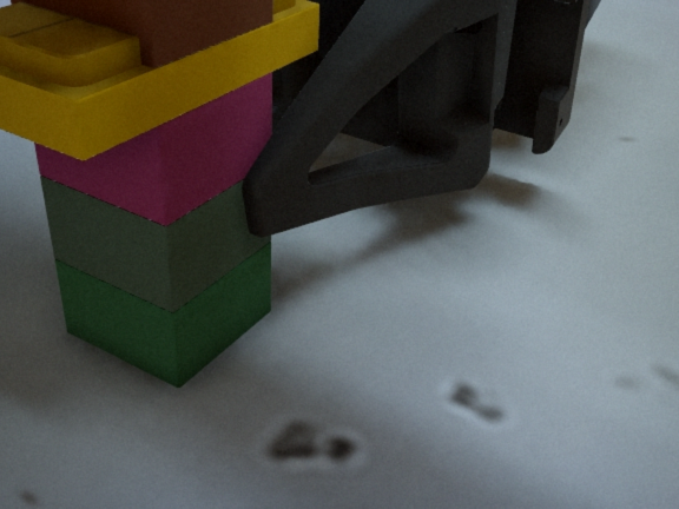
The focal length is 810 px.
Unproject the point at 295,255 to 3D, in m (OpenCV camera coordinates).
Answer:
(-0.011, 0.000, 0.206)

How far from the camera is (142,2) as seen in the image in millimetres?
121

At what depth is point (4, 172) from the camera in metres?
0.235

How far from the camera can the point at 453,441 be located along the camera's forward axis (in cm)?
15.4

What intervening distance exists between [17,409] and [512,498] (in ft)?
0.311

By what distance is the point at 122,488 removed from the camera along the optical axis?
0.466ft

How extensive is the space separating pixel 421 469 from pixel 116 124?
0.265 ft

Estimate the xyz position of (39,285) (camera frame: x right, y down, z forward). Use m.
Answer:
(-0.070, 0.007, 0.190)

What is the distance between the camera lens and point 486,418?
16.0 cm

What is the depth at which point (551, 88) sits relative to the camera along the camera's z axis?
21.5 centimetres

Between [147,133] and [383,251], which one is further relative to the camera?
[383,251]

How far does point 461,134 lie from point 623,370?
6.8cm

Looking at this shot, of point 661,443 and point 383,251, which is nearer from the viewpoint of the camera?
point 661,443

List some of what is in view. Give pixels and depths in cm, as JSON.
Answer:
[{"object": "yellow flat brick", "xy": [94, 88], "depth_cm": 11.9}]

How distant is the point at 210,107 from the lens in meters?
0.142

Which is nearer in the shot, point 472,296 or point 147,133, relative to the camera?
point 147,133

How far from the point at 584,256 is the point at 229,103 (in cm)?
11.1

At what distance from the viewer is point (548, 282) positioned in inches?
7.90
